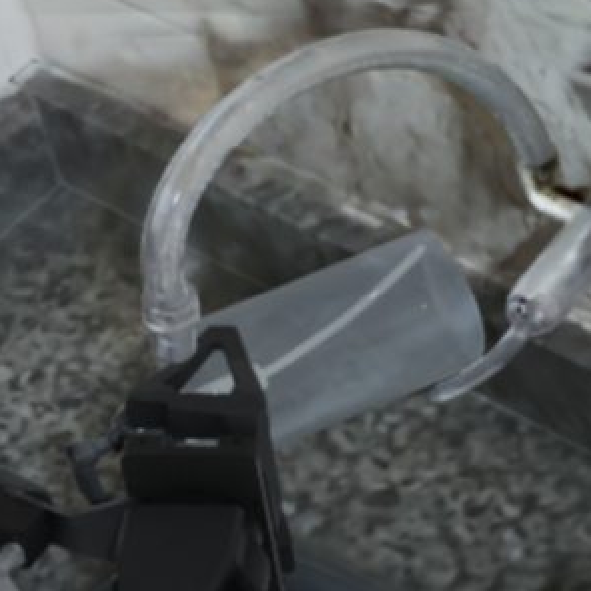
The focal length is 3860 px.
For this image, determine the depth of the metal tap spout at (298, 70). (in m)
1.74 meters.
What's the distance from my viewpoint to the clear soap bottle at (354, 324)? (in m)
1.89 meters.
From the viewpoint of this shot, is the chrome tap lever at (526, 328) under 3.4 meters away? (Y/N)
Y.
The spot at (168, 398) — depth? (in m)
1.82 meters.
